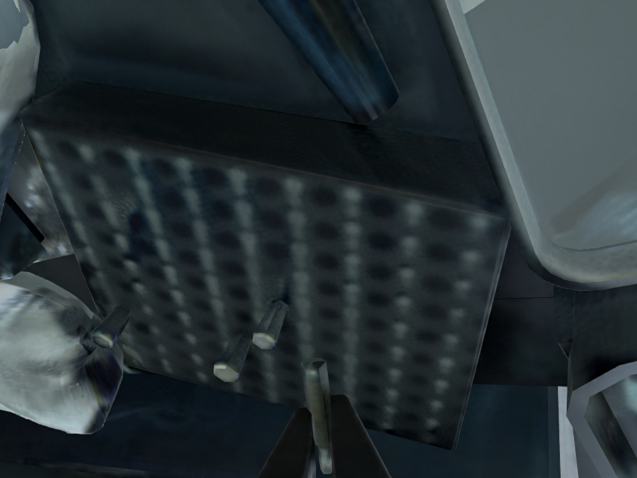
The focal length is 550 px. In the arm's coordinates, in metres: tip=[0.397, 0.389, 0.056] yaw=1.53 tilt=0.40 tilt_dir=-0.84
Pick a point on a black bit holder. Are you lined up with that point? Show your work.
Black bit holder: at (187, 212)
Where the gripper would land: (348, 339)
Gap right in the picture ≈ -0.034 m
Gap up in the picture ≈ 0.031 m
Picture right, in the arm's axes = (cos(yaw), sin(yaw)) = (cos(1.53), sin(1.53)) = (0.041, 0.999)
Picture up, in the arm's axes = (-sin(yaw), cos(yaw)) = (-0.999, 0.041)
Move = gap right · picture right + gap up · picture up = -0.034 · (0.041, 0.999) + 0.031 · (-0.999, 0.041) = (-0.032, -0.033) m
New position = tip + move = (0.397, 0.389) + (-0.032, -0.033) = (0.365, 0.356) m
Distance to move = √((-0.032)² + (-0.033)²) = 0.046 m
Lined up (within 0.02 m)? 0.046 ≥ 0.02, so no
